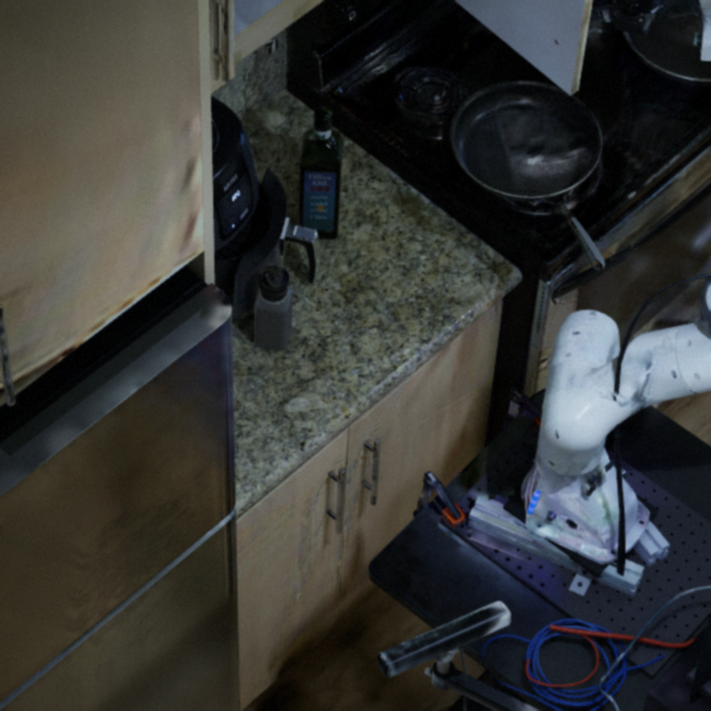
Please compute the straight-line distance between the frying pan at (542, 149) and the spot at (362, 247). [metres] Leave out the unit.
0.4
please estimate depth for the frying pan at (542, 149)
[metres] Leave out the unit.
4.6
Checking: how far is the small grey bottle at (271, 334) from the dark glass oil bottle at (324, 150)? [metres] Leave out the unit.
0.3
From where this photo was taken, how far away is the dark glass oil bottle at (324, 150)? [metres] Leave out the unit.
4.4
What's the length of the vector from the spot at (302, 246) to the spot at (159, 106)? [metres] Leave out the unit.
1.4
